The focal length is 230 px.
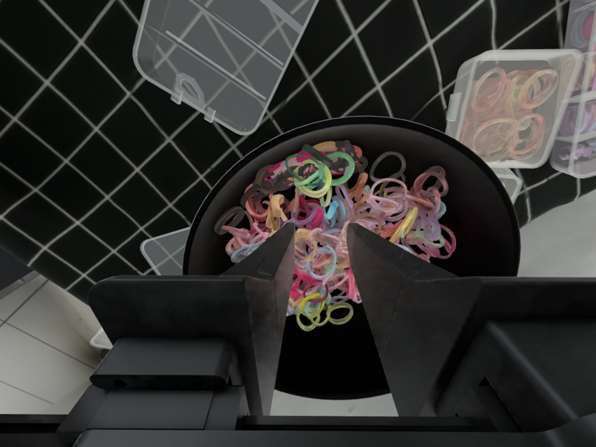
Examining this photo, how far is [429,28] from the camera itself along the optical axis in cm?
13.6

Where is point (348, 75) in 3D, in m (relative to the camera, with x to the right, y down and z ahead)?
(0.033, -0.097, 0.150)

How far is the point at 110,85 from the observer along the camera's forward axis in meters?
0.150

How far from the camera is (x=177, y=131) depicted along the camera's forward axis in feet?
0.545

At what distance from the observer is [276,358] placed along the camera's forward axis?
0.075 meters

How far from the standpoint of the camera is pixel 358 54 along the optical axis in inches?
5.71

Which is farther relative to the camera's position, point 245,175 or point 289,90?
point 289,90

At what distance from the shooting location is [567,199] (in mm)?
180

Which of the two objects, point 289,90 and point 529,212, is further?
point 529,212

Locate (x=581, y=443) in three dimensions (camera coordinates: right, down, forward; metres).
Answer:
(0.035, 0.027, 0.028)

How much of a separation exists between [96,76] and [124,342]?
7.21 inches

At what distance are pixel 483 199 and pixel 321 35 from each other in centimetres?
13.6

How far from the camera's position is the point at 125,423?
0.123 ft

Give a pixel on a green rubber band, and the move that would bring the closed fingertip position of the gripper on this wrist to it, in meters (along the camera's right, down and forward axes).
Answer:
(344, 177), offset (0.015, -0.031, 0.016)

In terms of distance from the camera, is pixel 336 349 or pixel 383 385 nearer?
pixel 383 385

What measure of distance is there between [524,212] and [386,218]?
119 millimetres

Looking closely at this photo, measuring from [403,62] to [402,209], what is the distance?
9.3 cm

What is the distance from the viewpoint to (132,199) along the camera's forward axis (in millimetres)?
183
